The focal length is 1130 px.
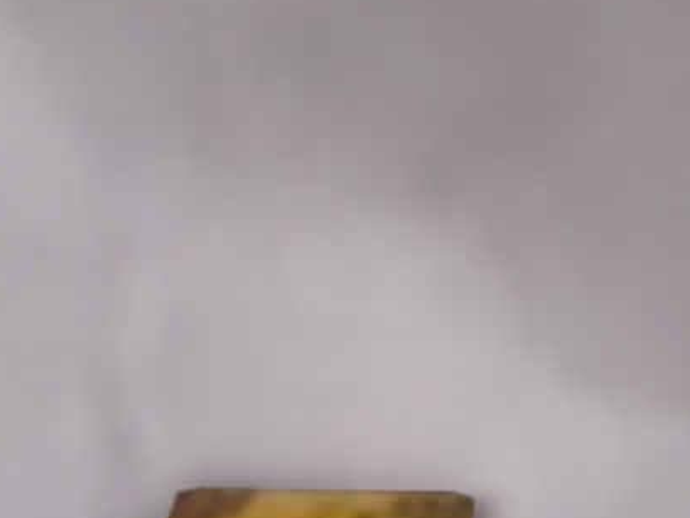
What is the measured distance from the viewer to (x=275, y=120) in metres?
0.126

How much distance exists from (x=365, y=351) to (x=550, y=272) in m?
0.025

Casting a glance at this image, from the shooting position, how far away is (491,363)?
0.457 ft

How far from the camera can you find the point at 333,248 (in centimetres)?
13.1

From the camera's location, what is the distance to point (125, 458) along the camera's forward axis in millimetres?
129

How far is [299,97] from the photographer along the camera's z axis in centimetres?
12.6

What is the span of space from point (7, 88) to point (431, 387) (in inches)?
2.34

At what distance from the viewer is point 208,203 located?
126 millimetres

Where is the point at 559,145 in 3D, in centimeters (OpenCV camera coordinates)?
(2.6, -1.4, 13.6)

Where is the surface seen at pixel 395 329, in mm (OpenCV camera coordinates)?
(6, 8, 135)

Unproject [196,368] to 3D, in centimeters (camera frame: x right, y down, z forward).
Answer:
(-1.7, 1.3, 12.9)

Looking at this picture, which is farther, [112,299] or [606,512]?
[606,512]

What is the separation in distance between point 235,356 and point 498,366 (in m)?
0.033

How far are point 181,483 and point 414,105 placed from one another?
0.051 meters

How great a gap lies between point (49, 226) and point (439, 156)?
0.146 ft

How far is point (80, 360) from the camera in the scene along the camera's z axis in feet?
0.413

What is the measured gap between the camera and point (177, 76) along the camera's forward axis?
0.402 ft

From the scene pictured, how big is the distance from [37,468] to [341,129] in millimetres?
51

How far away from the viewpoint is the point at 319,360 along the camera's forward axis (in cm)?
13.3
